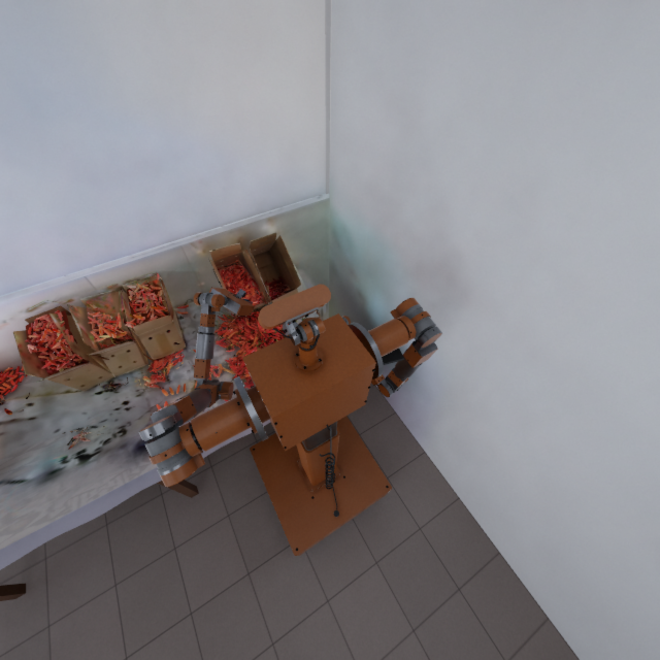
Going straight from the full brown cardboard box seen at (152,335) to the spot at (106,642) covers 144 cm.
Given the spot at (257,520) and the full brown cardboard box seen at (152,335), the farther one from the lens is the spot at (257,520).
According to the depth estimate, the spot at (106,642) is 143 cm from the camera.
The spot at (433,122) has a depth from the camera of 92 cm.
